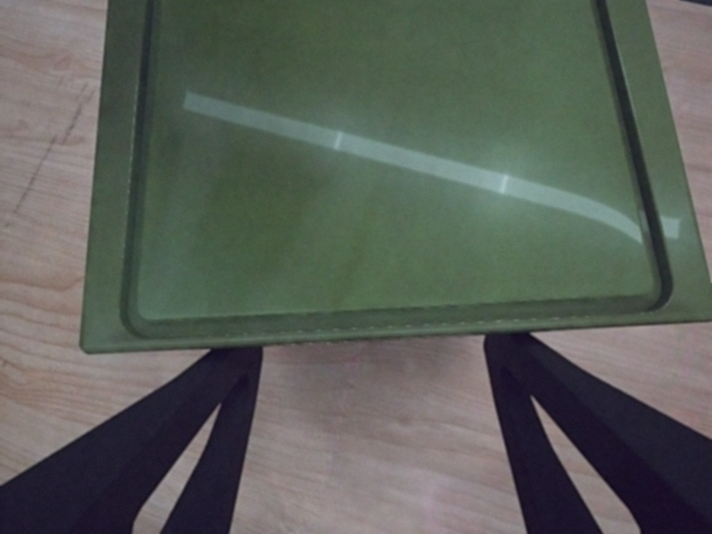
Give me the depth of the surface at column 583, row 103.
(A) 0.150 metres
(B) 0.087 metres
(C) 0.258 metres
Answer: (B) 0.087 metres
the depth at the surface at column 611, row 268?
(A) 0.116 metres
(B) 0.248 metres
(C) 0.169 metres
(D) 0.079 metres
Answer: (D) 0.079 metres
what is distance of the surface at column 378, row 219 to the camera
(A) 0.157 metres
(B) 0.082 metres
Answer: (B) 0.082 metres
